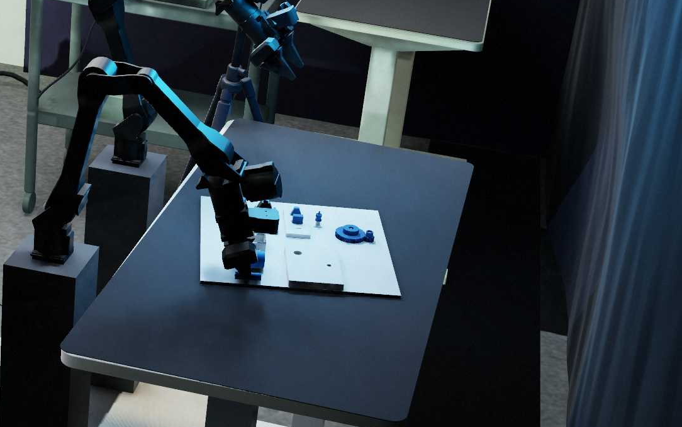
distance from camera to the light stand @ (x=232, y=81) (m): 3.24
the large blue gear @ (x=358, y=234) z-depth (m): 2.77
lens-to-point at (x=99, y=69) distance (m): 2.36
farther target (the point at (x=508, y=385), the point at (x=257, y=218)): point at (x=508, y=385)
depth difference (the point at (x=516, y=326) farther than the point at (x=177, y=240)) (m): 1.68
depth to the point at (x=125, y=340) (m): 2.30
the point at (x=204, y=269) camera distance (m): 2.56
